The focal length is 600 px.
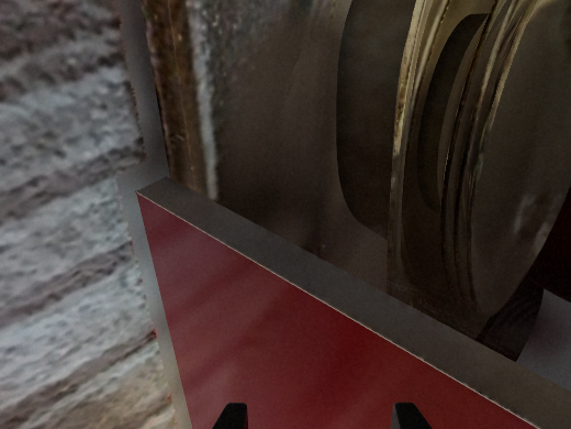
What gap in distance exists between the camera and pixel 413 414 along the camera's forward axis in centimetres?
12.0

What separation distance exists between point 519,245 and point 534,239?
12 millimetres

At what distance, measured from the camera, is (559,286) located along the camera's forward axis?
17.99 inches

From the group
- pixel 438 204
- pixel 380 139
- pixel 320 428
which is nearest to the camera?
pixel 320 428

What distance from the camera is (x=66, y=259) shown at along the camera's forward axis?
32.3 cm

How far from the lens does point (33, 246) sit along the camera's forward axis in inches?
12.06

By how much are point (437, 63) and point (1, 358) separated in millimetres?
273

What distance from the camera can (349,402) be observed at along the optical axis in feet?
0.758

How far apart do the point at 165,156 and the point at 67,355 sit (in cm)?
12.7

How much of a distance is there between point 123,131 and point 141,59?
0.038m

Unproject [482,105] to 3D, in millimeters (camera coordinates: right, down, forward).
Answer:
(94, -52, 288)

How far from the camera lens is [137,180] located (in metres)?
0.339

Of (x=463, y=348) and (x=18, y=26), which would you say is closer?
(x=463, y=348)

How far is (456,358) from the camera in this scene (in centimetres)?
18.8

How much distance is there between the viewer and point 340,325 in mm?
212

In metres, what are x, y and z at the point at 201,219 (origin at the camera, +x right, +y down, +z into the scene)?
(-0.036, 0.002, 0.261)

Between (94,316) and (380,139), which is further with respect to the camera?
(94,316)

